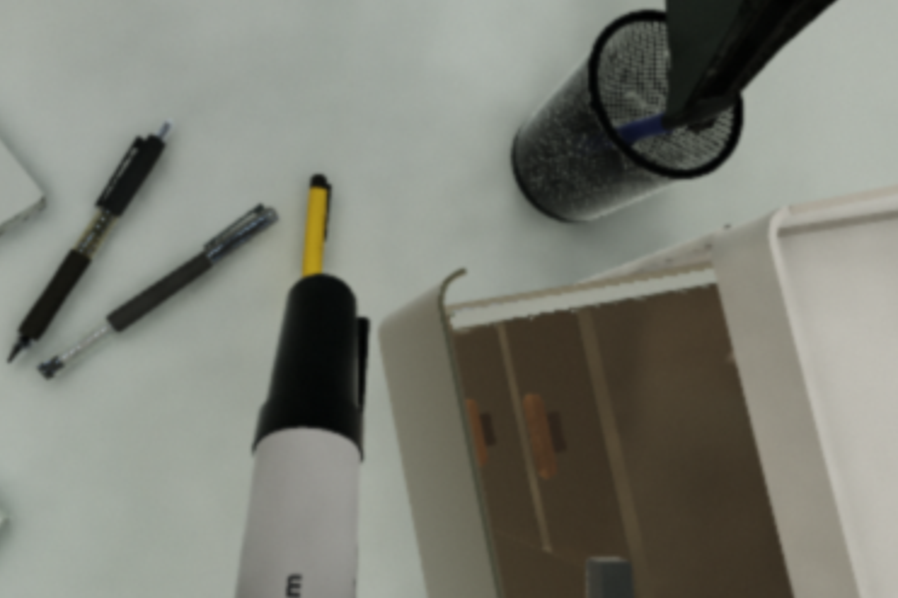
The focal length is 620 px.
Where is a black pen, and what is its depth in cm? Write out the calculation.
Location: (54, 296)
Opposite edges: (13, 362), (165, 119)
Apparent size = √((165 - 13)² + (362 - 119)²) = 287 px
Real size ≈ 14.8 cm
Distance = focal length · real size / apparent size = 620 · 14.8 / 287 = 32.0 cm
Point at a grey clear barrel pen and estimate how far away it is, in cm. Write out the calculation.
Location: (136, 308)
Opposite edges: (40, 372), (210, 259)
Apparent size = √((210 - 40)² + (372 - 259)²) = 204 px
Real size ≈ 9.9 cm
Distance = focal length · real size / apparent size = 620 · 9.9 / 204 = 30.1 cm
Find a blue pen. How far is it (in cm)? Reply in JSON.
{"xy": [666, 124], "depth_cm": 29.7}
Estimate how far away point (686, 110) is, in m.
0.278
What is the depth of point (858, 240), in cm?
17.9
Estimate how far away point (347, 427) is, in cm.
8.9
